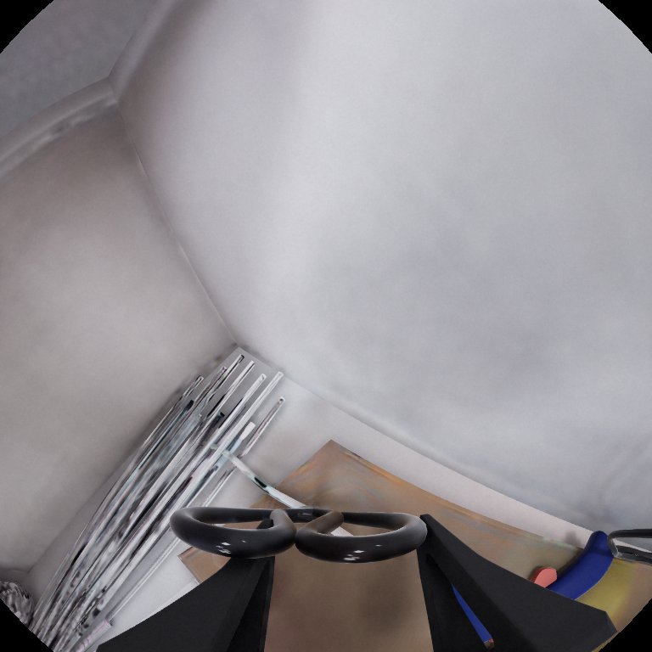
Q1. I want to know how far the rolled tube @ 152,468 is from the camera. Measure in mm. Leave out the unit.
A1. 230

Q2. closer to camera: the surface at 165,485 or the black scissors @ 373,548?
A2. black scissors @ 373,548

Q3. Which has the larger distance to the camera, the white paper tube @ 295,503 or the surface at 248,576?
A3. white paper tube @ 295,503

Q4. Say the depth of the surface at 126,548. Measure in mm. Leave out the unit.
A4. 174

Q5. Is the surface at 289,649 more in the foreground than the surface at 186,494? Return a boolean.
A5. true

